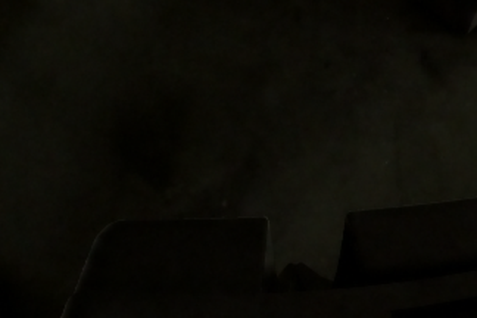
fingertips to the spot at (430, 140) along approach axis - 17 cm
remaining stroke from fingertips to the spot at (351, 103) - 20 cm
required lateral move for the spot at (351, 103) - right
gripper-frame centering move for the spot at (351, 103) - 6 cm right, 4 cm down
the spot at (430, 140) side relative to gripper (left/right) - right
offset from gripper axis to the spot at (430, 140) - 12 cm right, 5 cm down
